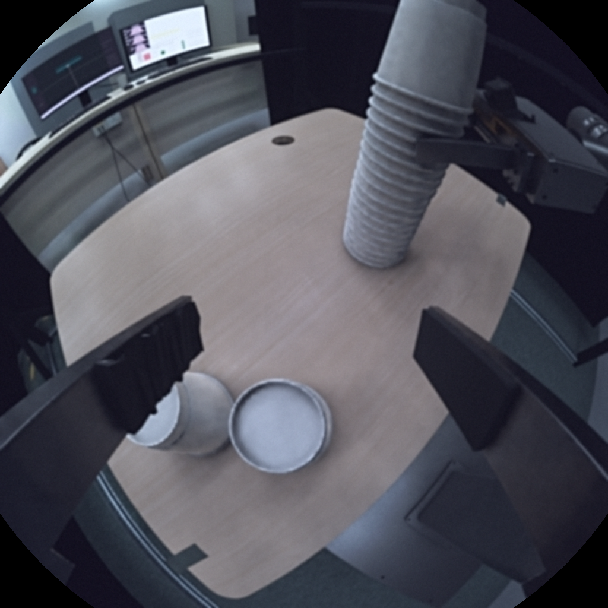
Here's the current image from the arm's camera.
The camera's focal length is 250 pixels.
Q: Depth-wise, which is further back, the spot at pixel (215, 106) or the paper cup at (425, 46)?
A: The spot at pixel (215, 106).
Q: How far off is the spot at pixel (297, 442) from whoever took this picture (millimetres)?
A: 141 millimetres.
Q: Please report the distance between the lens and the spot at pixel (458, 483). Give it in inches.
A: 15.0 inches.
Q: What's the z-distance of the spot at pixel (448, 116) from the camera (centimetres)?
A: 12.9 centimetres.
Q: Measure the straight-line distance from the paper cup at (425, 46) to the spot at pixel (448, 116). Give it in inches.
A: 2.2 inches.
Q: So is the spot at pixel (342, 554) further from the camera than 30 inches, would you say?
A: No.
